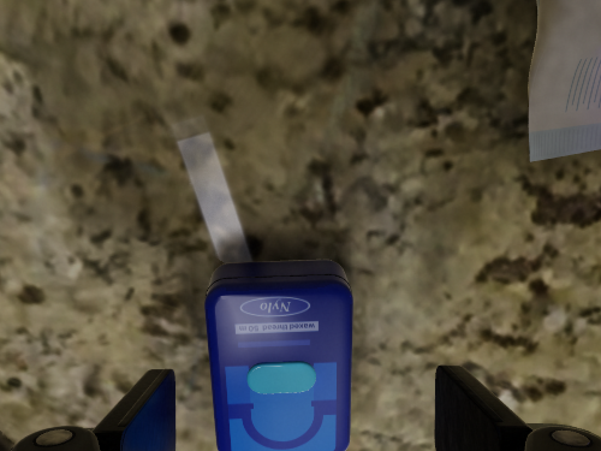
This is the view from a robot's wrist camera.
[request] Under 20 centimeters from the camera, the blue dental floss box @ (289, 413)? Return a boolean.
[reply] true
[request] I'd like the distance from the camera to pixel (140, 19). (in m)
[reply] about 0.123 meters
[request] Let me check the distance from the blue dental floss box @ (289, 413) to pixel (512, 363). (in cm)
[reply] about 7.4 centimeters
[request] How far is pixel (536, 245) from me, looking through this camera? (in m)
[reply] about 0.147 meters
